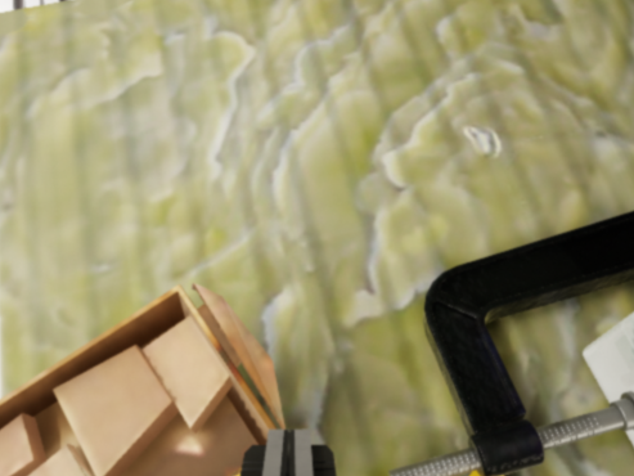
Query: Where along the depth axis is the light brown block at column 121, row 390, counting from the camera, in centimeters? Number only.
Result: 30.6
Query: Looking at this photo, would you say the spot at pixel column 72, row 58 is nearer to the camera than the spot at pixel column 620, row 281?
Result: no
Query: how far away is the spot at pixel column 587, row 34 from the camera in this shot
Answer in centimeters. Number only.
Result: 53.9
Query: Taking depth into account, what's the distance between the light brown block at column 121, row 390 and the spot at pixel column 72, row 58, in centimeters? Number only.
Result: 34.5
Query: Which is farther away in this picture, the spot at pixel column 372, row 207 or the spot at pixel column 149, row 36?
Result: spot at pixel column 149, row 36
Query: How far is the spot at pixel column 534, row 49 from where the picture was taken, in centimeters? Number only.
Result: 53.4
